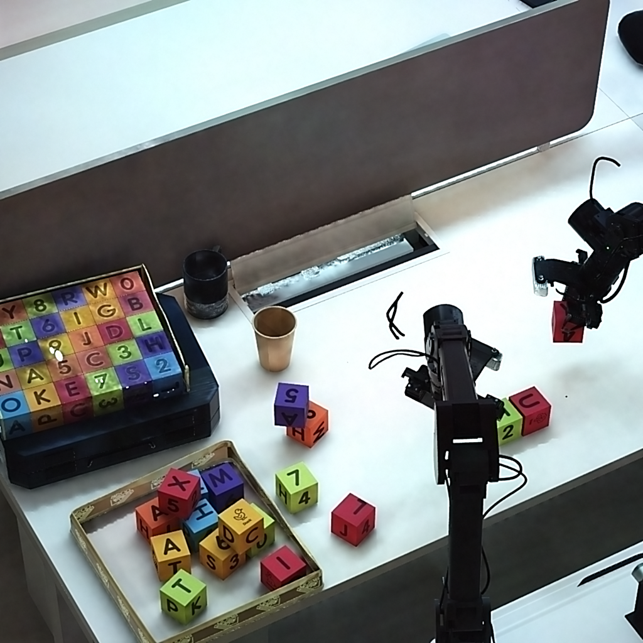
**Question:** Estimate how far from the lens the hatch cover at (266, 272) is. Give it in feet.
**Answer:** 11.6 feet

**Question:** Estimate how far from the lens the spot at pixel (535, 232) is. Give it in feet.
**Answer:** 11.9 feet

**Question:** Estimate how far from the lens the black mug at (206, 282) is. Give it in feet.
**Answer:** 11.2 feet

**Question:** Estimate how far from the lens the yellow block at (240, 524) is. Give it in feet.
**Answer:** 9.9 feet

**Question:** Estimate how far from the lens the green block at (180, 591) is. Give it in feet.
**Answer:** 9.8 feet

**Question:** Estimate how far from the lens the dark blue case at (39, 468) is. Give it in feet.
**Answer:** 10.4 feet

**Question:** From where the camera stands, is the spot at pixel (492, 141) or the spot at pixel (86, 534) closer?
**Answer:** The spot at pixel (86, 534)

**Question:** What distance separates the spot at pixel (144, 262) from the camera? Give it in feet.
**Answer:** 11.3 feet

